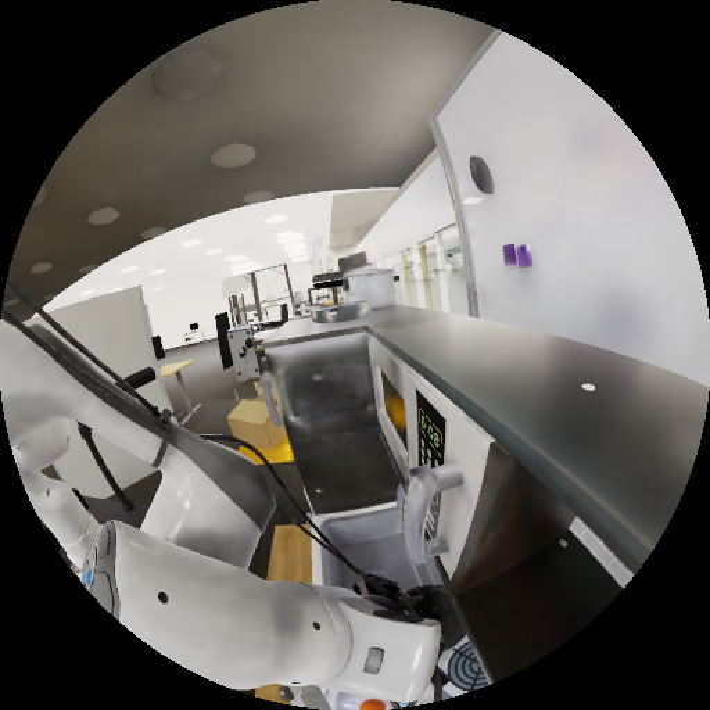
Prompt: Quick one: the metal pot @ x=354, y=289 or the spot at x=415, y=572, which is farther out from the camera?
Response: metal pot @ x=354, y=289

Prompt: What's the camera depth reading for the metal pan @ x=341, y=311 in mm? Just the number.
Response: 399

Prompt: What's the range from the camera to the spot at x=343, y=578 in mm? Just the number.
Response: 328

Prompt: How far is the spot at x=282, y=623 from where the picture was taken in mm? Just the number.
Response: 64

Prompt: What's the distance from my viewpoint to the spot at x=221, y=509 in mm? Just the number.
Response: 131

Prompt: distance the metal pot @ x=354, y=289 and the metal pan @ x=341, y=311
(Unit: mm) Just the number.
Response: 146

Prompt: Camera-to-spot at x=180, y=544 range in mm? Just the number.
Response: 100

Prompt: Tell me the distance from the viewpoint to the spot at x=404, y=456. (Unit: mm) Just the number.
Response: 248

